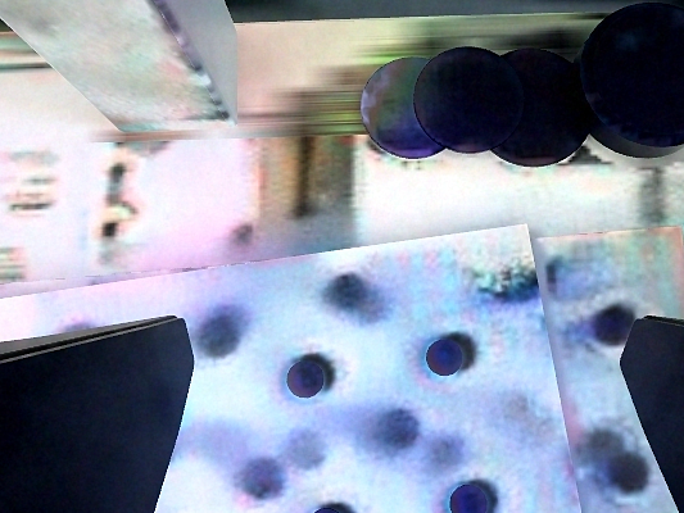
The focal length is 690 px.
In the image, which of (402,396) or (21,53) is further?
(21,53)

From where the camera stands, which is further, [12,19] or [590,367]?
[590,367]

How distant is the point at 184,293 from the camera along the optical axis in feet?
0.828

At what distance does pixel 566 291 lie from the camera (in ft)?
0.851

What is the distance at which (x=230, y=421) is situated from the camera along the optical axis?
24.6 centimetres

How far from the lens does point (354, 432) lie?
0.246m

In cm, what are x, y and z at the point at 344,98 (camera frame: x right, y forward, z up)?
(0.1, 27.7, 6.4)

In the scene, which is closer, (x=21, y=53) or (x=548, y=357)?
(x=548, y=357)

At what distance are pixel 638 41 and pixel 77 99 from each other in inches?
8.66

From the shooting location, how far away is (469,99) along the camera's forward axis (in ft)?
0.888

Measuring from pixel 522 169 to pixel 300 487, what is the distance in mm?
147

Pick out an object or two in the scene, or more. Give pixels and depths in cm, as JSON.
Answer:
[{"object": "black disc", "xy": [546, 142], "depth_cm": 27.0}]

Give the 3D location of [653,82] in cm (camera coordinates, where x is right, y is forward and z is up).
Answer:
(11.7, 25.6, 6.5)

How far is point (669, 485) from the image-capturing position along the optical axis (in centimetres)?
10.0

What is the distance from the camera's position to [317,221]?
27.0cm

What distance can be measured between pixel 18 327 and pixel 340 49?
162 millimetres

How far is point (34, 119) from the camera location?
0.279 metres

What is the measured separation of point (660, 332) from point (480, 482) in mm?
158
